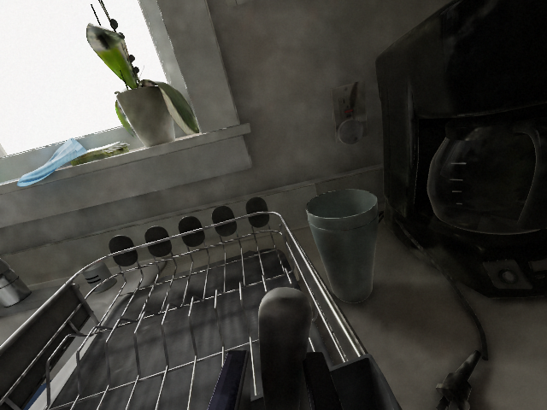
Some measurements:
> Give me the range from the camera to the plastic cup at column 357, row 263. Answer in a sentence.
That's 280 mm.
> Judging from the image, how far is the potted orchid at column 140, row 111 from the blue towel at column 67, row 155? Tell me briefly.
Approximately 209 mm.
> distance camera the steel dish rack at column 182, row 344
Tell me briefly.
About 291 mm.
